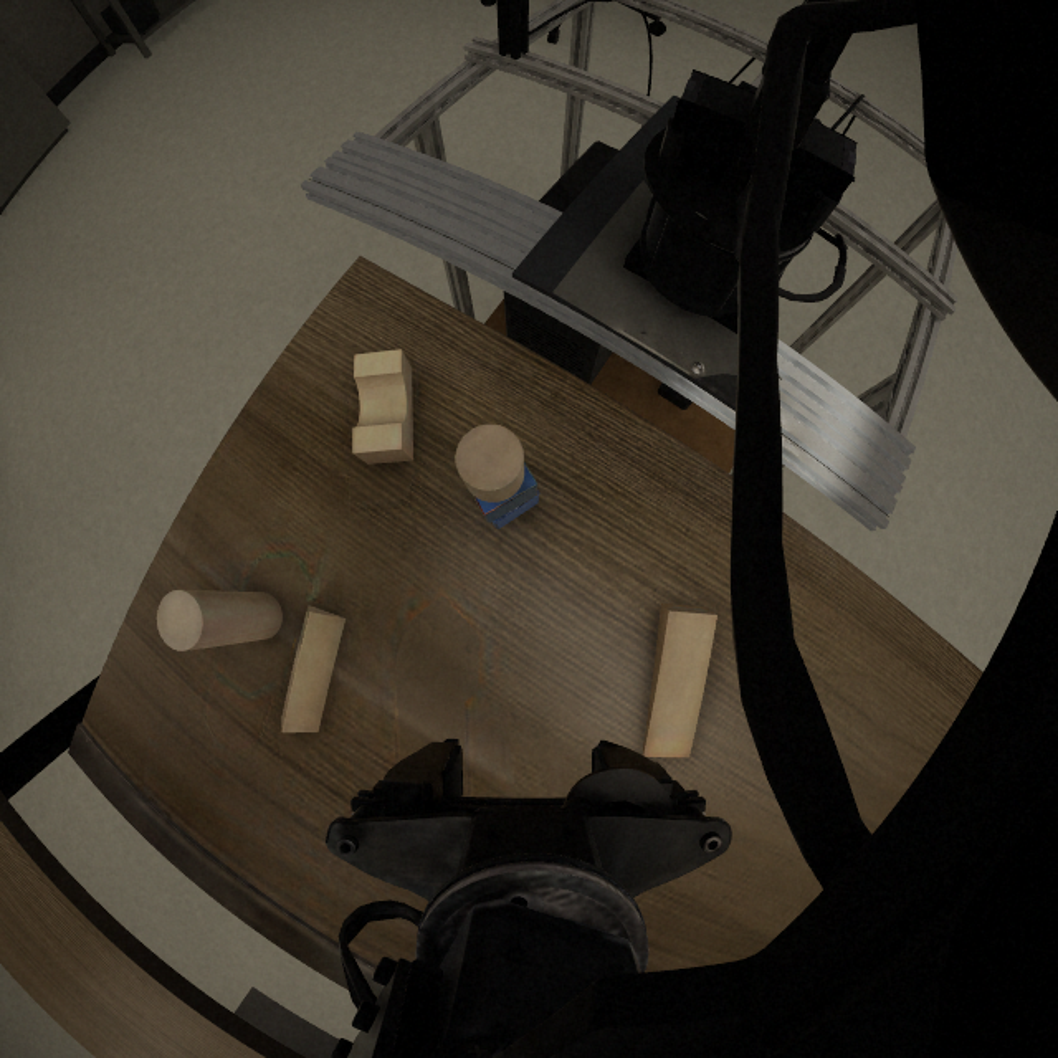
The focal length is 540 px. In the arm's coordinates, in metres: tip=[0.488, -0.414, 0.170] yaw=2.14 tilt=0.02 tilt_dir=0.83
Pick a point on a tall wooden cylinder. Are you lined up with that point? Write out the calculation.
Tall wooden cylinder: at (190, 615)
Spot straight below the gripper: (527, 703)
Error right in the image ≈ -0.157 m
Error up in the image ≈ 0.049 m
Image right, in the arm's axes = (cos(yaw), sin(yaw)) = (cos(2.14), sin(2.14)) = (-0.539, 0.842)
Image up, in the arm's axes = (-sin(yaw), cos(yaw)) = (-0.842, -0.539)
Move = error right * image right + error up * image up = -0.157 * (-0.539, 0.842) + 0.049 * (-0.842, -0.539) = (0.043, -0.159) m
Goal = tip + move = (0.488, -0.414) + (0.043, -0.159) = (0.531, -0.573) m
Distance to move = sqrt(0.043^2 + (-0.159)^2) = 0.165 m
Lined up (within 0.02 m)? 0.165 >= 0.02, so no
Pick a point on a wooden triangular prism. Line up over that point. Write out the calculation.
Wooden triangular prism: at (311, 675)
Spot straight below the gripper: (527, 703)
Error right in the image ≈ -0.125 m
Error up in the image ≈ 0.014 m
Image right, in the arm's axes = (cos(yaw), sin(yaw)) = (cos(2.14), sin(2.14)) = (-0.539, 0.842)
Image up, in the arm's axes = (-sin(yaw), cos(yaw)) = (-0.842, -0.539)
Move = error right * image right + error up * image up = -0.125 * (-0.539, 0.842) + 0.014 * (-0.842, -0.539) = (0.056, -0.113) m
Goal = tip + move = (0.488, -0.414) + (0.056, -0.113) = (0.544, -0.527) m
Distance to move = sqrt(0.056^2 + (-0.113)^2) = 0.126 m
Lined up already (within 0.02 m)? 0.126 >= 0.02, so no
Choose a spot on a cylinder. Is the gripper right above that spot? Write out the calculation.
Cylinder: at (490, 460)
Spot straight below the gripper: (527, 703)
Error right in the image ≈ -0.016 m
Error up in the image ≈ 0.120 m
Image right, in the arm's axes = (cos(yaw), sin(yaw)) = (cos(2.14), sin(2.14)) = (-0.539, 0.842)
Image up, in the arm's axes = (-sin(yaw), cos(yaw)) = (-0.842, -0.539)
Move = error right * image right + error up * image up = -0.016 * (-0.539, 0.842) + 0.120 * (-0.842, -0.539) = (-0.092, -0.078) m
Goal = tip + move = (0.488, -0.414) + (-0.092, -0.078) = (0.396, -0.492) m
Distance to move = sqrt((-0.092)^2 + (-0.078)^2) = 0.121 m
Lined up (within 0.02 m)? 0.121 >= 0.02, so no
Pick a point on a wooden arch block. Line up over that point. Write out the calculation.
Wooden arch block: at (386, 372)
Spot straight below the gripper: (527, 703)
Error right in the image ≈ -0.081 m
Error up in the image ≈ 0.186 m
Image right, in the arm's axes = (cos(yaw), sin(yaw)) = (cos(2.14), sin(2.14)) = (-0.539, 0.842)
Image up, in the arm's axes = (-sin(yaw), cos(yaw)) = (-0.842, -0.539)
Move = error right * image right + error up * image up = -0.081 * (-0.539, 0.842) + 0.186 * (-0.842, -0.539) = (-0.113, -0.168) m
Goal = tip + move = (0.488, -0.414) + (-0.113, -0.168) = (0.375, -0.582) m
Distance to move = sqrt((-0.113)^2 + (-0.168)^2) = 0.202 m
Lined up already (within 0.02 m)? 0.202 >= 0.02, so no
